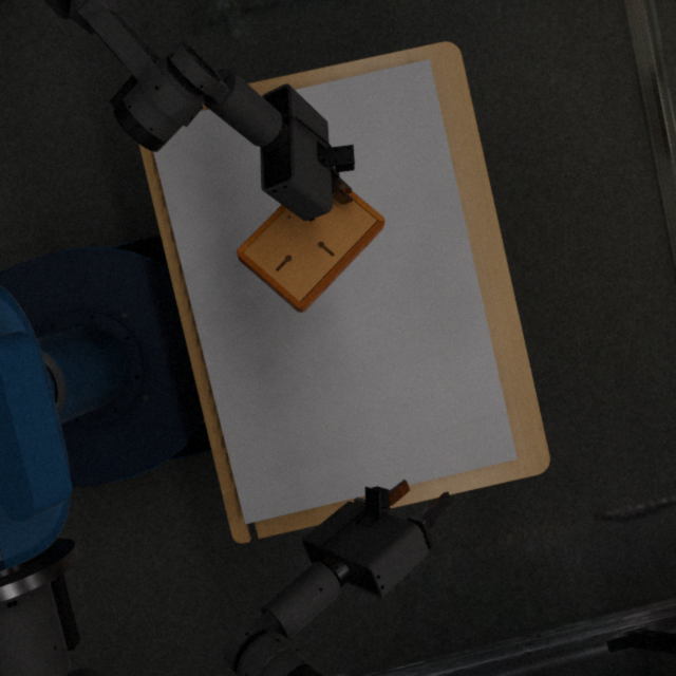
### Along the viewing direction, how far away is the spot at column 173, row 27 (cm)? Round it. Format: JSON
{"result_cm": 188}

### Along the viewing direction, how far away is the spot at column 345, row 179 (cm)? Round it. Format: JSON
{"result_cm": 133}

### Along the viewing direction, how far away is the spot at column 380, row 533 (cm)? Round it. Format: JSON
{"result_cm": 90}

### Along the viewing direction, how far away is the spot at column 205, row 627 (cm)? Round it. Format: JSON
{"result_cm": 197}

### Along the viewing direction, how far away is the spot at column 527, row 201 (cm)? Round it. Format: JSON
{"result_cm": 193}

